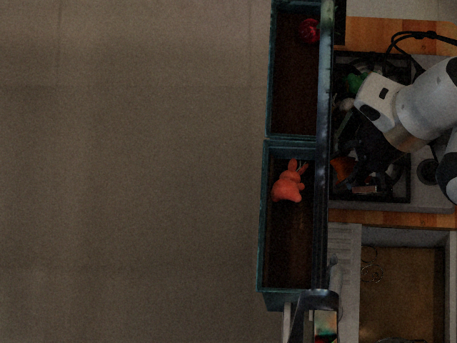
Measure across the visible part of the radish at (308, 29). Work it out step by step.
Real size ≈ 4.1 cm
Opposite edges: (308, 43), (309, 18)
Size in pixels = √((309 - 308)² + (43 - 18)²) = 25 px
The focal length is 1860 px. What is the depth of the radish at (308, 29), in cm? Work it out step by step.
Distance = focal length · real size / size in pixels = 1860 · 4.1 / 25 = 305.0 cm
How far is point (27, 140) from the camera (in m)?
3.78
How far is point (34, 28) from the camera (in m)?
3.89
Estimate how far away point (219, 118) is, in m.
3.82
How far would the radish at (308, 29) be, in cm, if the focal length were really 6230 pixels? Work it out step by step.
Distance = focal length · real size / size in pixels = 6230 · 4.1 / 25 = 1021.7 cm
